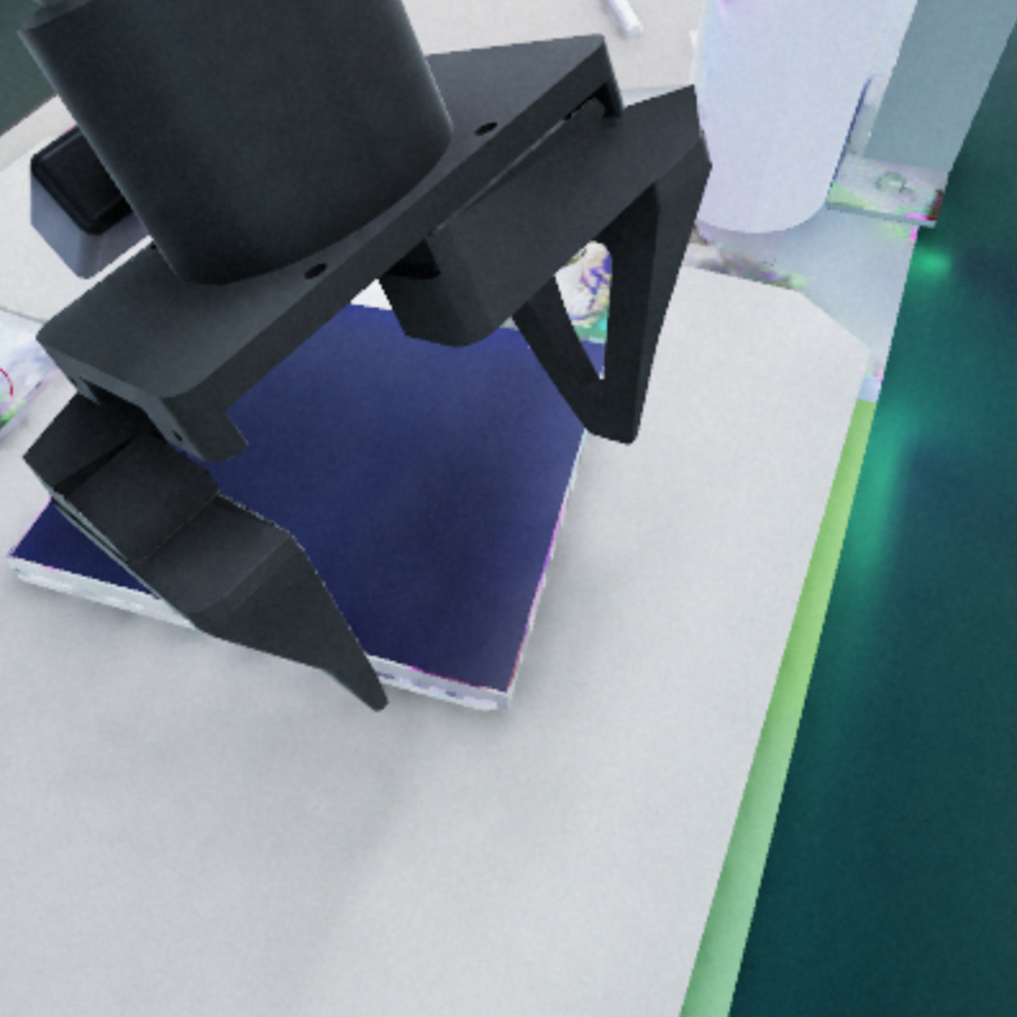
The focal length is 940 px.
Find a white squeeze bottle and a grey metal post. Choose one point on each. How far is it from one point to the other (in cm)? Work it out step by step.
White squeeze bottle: pixel (754, 44), depth ~ 31.5 cm
Grey metal post: pixel (928, 116), depth ~ 36.7 cm
Gap in the image plane ~ 8.9 cm
Depth gap = 36.7 - 31.5 = 5.2 cm
Straight-line distance = sqrt(gap in the image plane**2 + depth gap**2) = sqrt(8.9**2 + 5.2**2) = 10.3 cm
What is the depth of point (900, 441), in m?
0.303
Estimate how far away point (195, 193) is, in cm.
14.5
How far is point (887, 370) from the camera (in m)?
0.324
